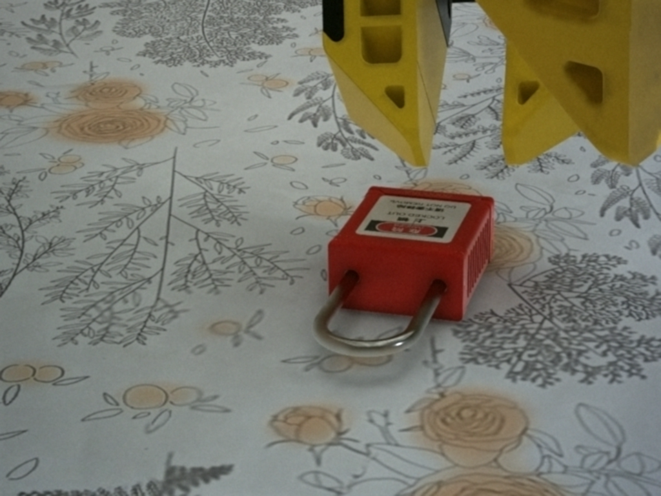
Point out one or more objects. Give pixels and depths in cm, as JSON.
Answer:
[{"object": "red padlock", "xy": [410, 265], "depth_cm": 42.4}]

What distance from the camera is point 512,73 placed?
0.394 metres

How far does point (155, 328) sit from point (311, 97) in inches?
8.15

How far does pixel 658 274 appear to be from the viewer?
0.455m

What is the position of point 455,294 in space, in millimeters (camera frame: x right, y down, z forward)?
(34, 13, 423)

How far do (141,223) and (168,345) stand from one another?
0.088 meters

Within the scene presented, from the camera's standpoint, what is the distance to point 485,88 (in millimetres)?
621

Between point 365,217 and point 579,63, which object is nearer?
point 579,63

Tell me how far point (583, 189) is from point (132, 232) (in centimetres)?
15.1

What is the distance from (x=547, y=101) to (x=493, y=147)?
0.165 m

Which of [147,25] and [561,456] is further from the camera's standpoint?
[147,25]

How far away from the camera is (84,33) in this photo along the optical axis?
0.704 meters

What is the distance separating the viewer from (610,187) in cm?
51.9

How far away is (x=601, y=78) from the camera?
201mm

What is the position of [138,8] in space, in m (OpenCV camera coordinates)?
(-0.092, -0.115, 0.744)

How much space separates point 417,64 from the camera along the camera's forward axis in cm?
40.1

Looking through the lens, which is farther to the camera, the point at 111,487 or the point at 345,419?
the point at 345,419

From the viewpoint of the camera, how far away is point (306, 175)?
533 mm
